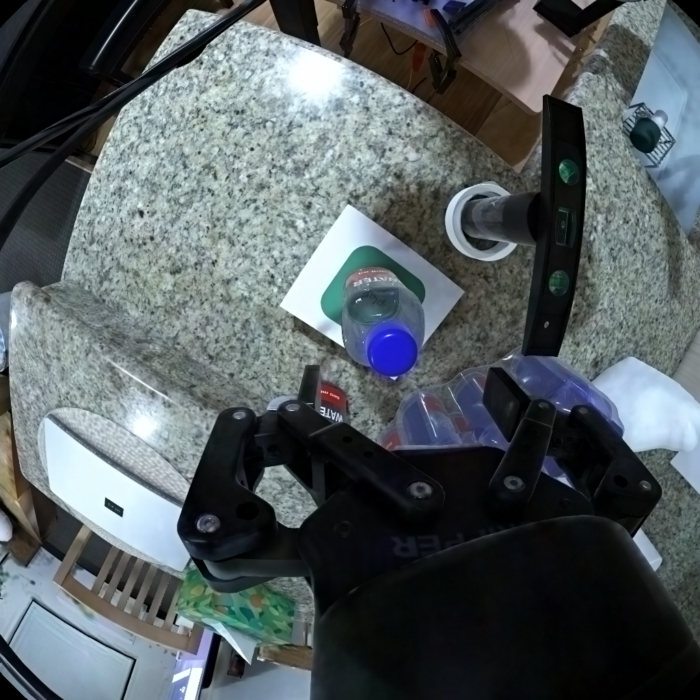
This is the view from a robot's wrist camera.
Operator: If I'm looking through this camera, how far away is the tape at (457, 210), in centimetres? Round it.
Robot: 35 centimetres
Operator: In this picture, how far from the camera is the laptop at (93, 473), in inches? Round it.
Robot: 15 inches
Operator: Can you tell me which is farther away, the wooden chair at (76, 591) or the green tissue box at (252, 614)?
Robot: the wooden chair
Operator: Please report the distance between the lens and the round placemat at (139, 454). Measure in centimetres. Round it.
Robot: 37 centimetres
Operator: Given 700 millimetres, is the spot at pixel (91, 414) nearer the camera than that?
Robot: yep
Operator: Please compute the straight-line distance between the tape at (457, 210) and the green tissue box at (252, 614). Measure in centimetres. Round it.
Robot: 70 centimetres
